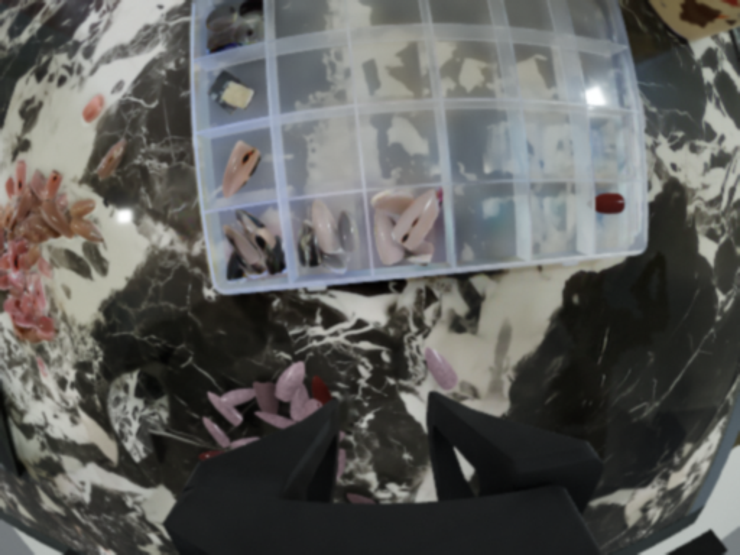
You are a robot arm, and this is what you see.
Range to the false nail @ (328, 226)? 144 millimeters
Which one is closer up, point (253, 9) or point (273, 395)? point (253, 9)
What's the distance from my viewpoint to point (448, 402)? 105 millimeters
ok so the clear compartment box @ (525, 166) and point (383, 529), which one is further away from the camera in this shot the clear compartment box @ (525, 166)
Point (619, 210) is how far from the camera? 142 millimeters
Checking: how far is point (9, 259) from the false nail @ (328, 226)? 217 millimeters
